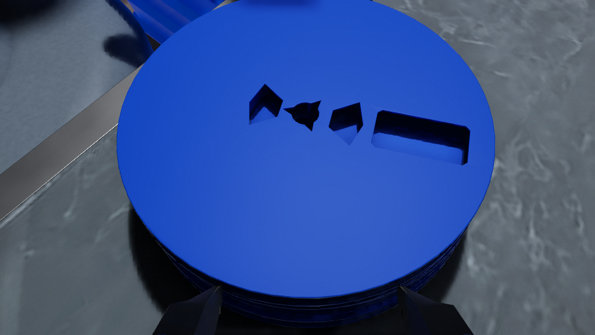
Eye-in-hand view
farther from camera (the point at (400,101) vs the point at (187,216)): point at (400,101)
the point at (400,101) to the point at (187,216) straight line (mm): 114
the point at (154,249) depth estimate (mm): 246
